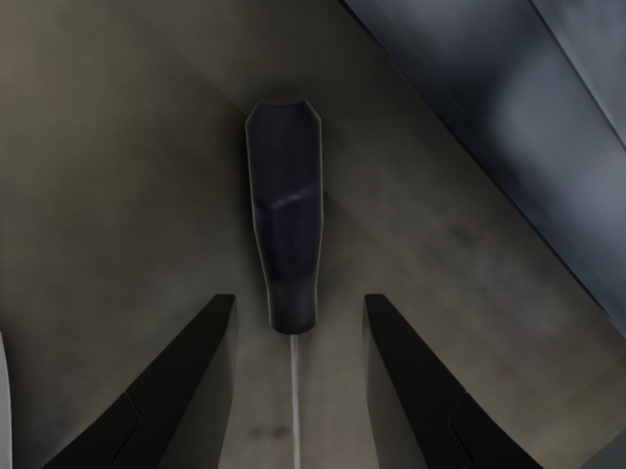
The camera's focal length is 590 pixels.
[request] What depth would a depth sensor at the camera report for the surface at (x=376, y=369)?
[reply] Somewhere near 105 millimetres.
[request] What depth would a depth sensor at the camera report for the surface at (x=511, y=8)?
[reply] Somewhere near 72 millimetres.
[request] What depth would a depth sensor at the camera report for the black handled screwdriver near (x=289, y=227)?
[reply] Somewhere near 128 millimetres.
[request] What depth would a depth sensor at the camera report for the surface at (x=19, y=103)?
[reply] Somewhere near 119 millimetres.
